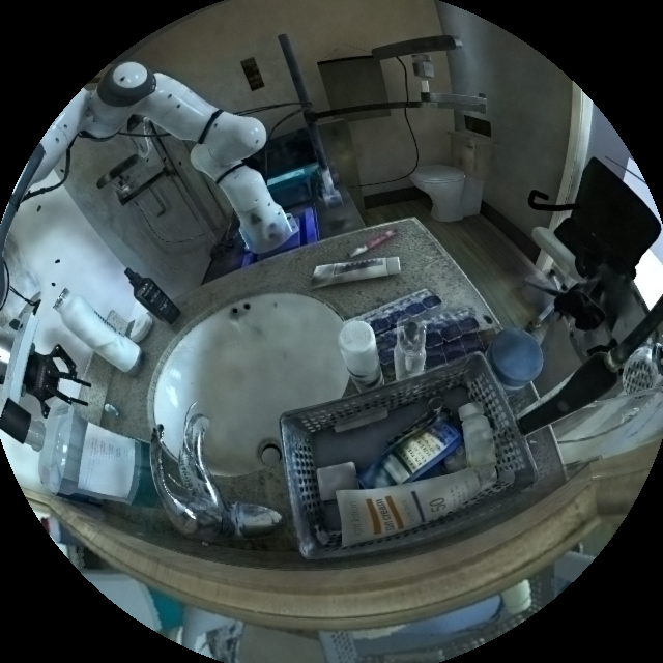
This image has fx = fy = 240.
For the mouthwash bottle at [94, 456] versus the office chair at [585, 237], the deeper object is the office chair.
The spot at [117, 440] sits 22 centimeters from the camera.
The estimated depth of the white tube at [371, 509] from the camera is 17 centimeters.
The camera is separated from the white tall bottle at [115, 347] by 36 centimeters.
